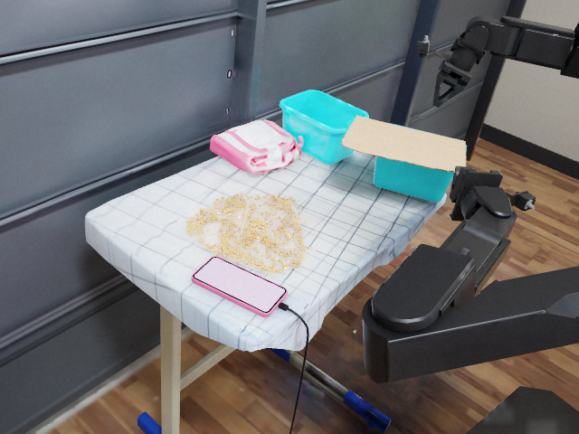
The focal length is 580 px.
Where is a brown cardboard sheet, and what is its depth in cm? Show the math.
Position in the image: (408, 145)
Endpoints: (347, 131), (465, 159)
Apparent span = sqrt((465 - 347)**2 + (159 - 131)**2) = 121 px
True span ~ 23.7 cm
Distance = focal length * true span / apparent span = 580 * 23.7 / 121 = 113.6 cm
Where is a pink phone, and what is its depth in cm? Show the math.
Position in the image: (249, 288)
Endpoints: (199, 267), (278, 304)
Apparent span = sqrt((278 - 199)**2 + (304 - 267)**2) = 87 px
True span ~ 15.6 cm
Distance = focal length * true span / apparent span = 580 * 15.6 / 87 = 104.0 cm
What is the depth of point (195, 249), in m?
1.05
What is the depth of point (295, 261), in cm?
104.8
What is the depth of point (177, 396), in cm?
136.0
